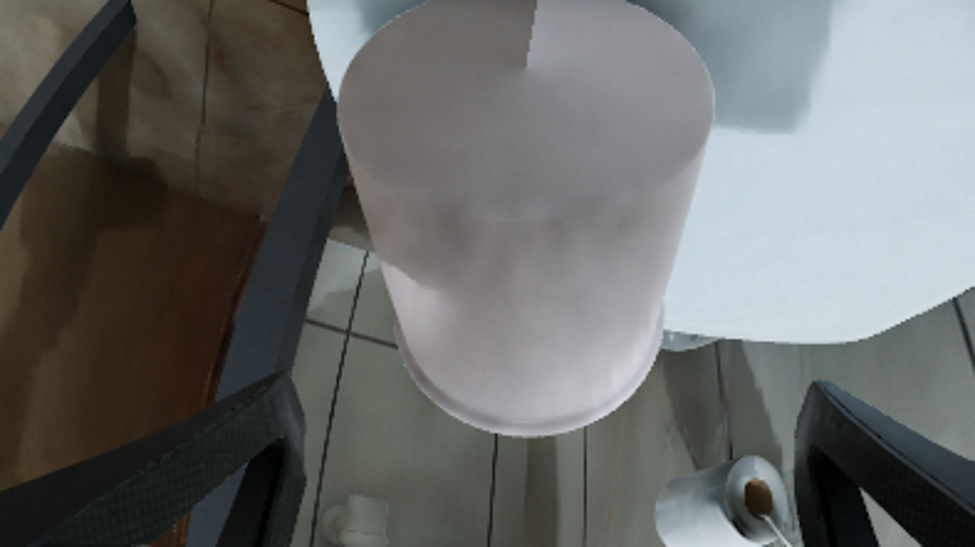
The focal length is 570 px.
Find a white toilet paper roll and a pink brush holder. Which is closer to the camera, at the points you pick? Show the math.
White toilet paper roll: at (721, 503), depth ≈ 46.0 cm
Pink brush holder: at (473, 149), depth ≈ 11.3 cm
Comparison: 11.3 < 46.0
Closer to the camera: pink brush holder
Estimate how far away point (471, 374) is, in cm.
16.2
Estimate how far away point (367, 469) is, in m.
0.865
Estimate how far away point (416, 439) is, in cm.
94.0
